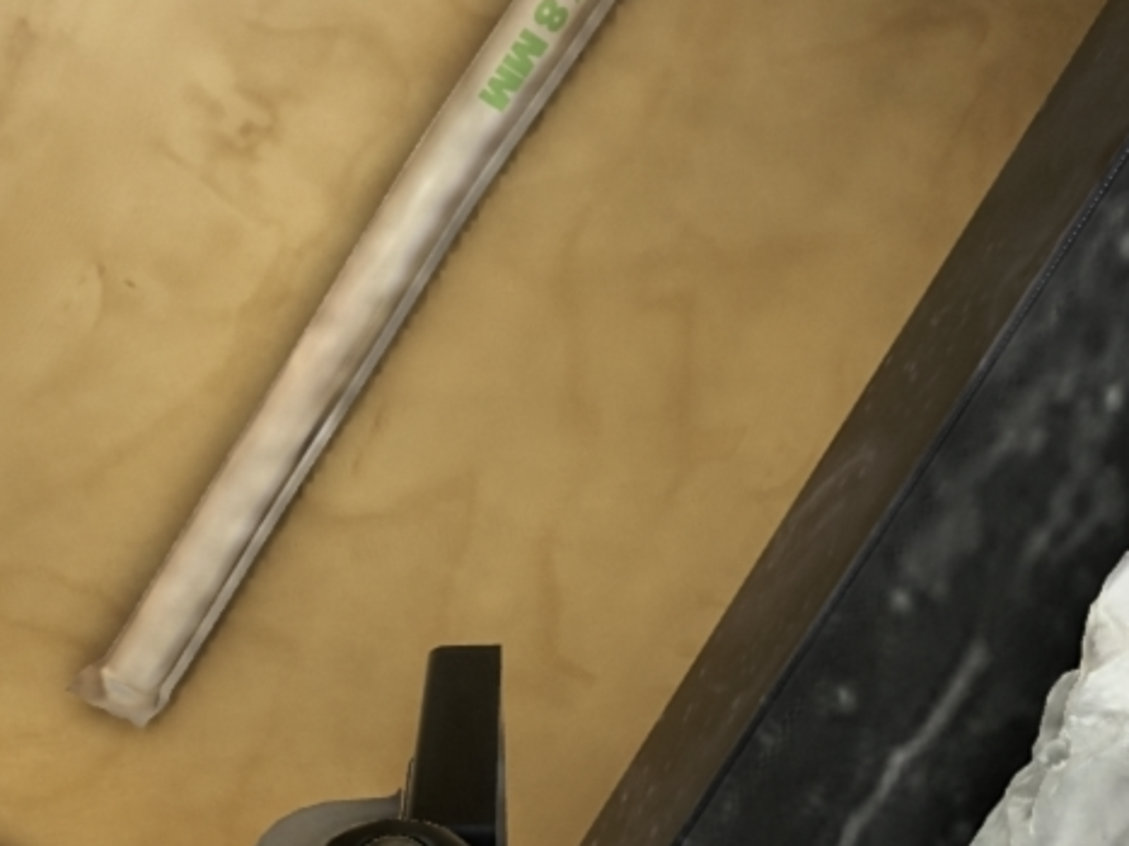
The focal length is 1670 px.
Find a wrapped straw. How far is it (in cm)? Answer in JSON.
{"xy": [247, 494], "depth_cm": 37.8}
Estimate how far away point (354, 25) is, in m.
0.352
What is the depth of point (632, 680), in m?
0.412
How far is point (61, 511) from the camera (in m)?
0.391
